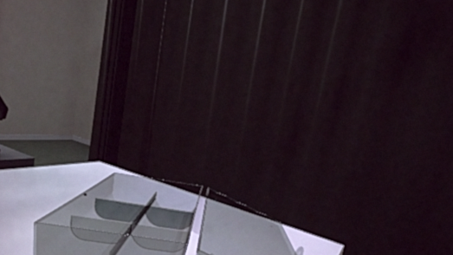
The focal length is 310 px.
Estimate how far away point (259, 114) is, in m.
1.46
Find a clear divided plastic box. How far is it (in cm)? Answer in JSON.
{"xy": [119, 218], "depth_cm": 36.7}
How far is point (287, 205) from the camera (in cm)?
141.1
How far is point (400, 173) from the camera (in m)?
1.17
